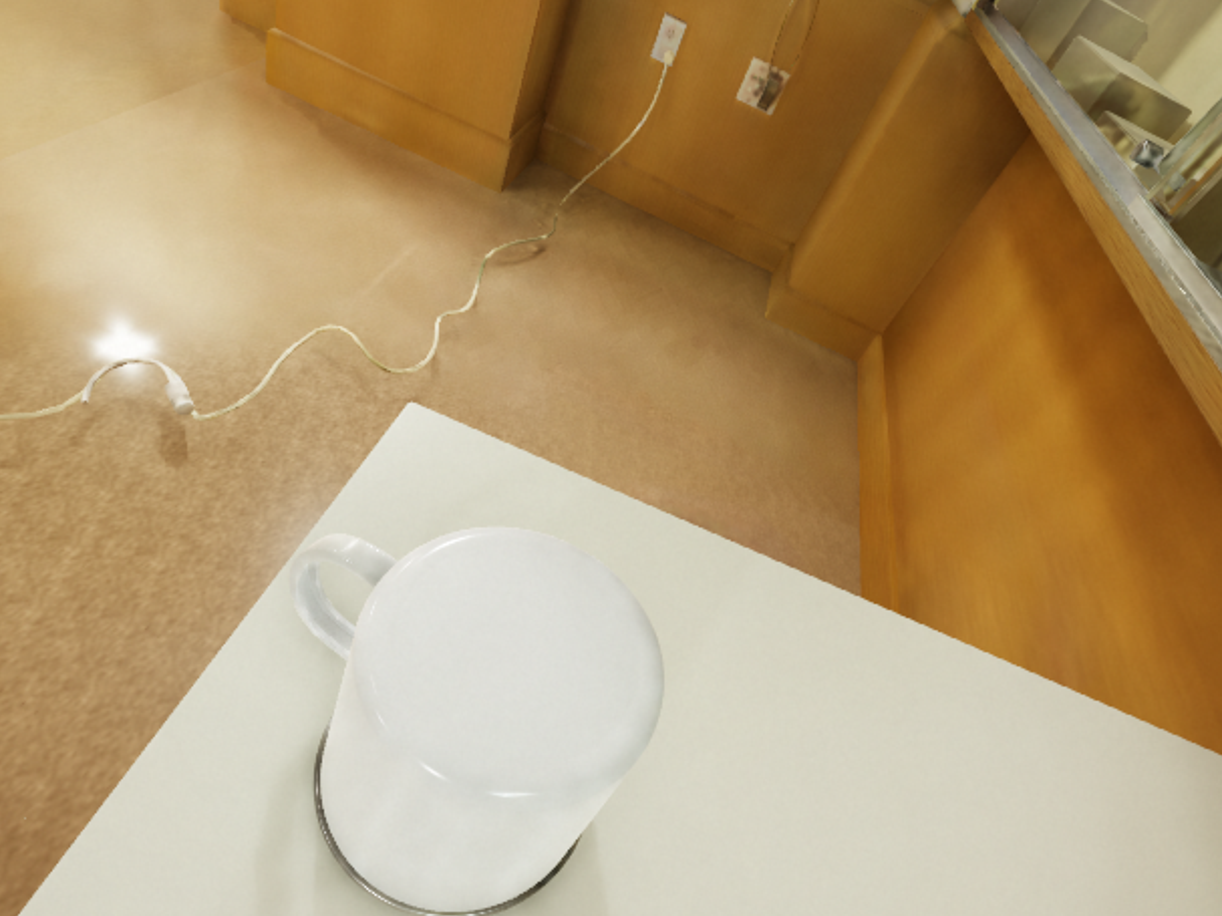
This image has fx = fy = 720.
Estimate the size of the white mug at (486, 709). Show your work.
Real size ≈ 12.2 cm
Opposite edges: (465, 529), (509, 907)
Size in the image = √((509 − 465)² + (907 − 529)²) = 381 px
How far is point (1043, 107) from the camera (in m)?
1.051
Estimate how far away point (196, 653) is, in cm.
101.4
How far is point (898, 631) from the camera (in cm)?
38.2
